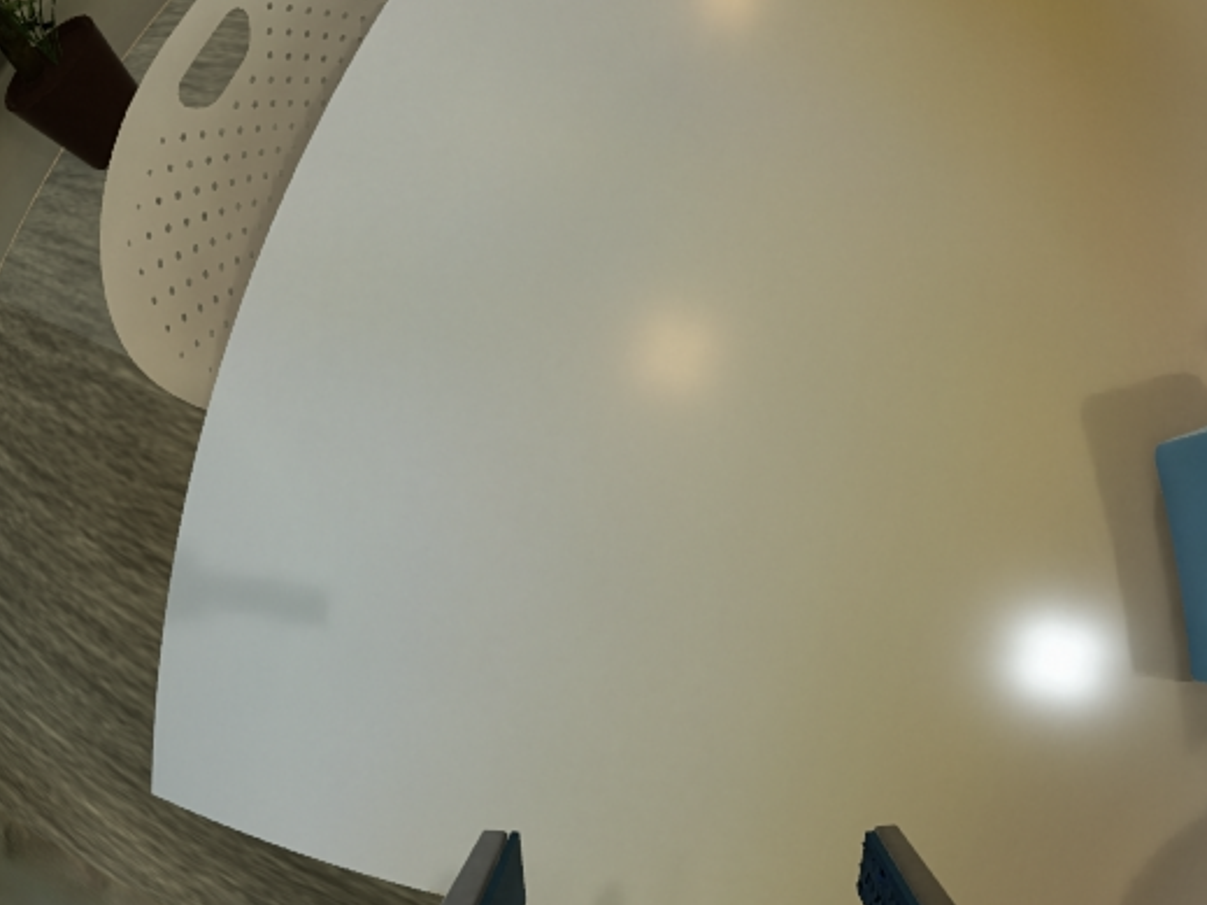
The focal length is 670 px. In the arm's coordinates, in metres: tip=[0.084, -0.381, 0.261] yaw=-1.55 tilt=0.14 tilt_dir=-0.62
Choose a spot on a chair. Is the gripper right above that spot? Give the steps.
Chair: pixel (131, 303)
Going straight down, the gripper lands at: (640, 694)
Error right in the image ≈ -0.305 m
Error up in the image ≈ 0.217 m
Image right, in the arm's axes = (cos(yaw), sin(yaw)) = (cos(-1.55), sin(-1.55)) = (0.021, -1.000)
Image up, in the arm's axes = (-sin(yaw), cos(yaw)) = (1.000, 0.021)
Move = error right × image right + error up × image up = -0.305 × (0.021, -1.000) + 0.217 × (1.000, 0.021) = (0.211, 0.310) m
New position = tip + move = (0.084, -0.381) + (0.211, 0.310) = (0.295, -0.071) m
Length of the move = √(0.211² + 0.310²) = 0.375 m
Lined up (within 0.02 m)? 0.375 ≥ 0.02, so no
